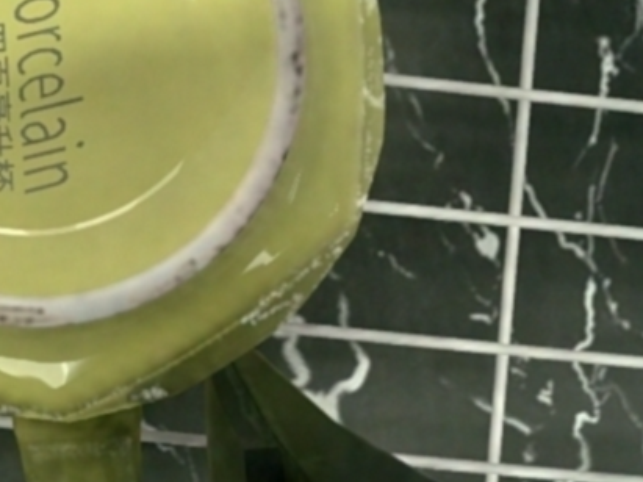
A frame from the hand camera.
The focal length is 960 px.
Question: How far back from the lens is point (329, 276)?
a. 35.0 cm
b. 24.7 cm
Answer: b

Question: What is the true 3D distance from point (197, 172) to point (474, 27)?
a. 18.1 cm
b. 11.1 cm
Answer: a

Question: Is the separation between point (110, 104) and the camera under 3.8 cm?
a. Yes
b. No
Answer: b

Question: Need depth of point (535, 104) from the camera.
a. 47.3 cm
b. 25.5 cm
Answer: b

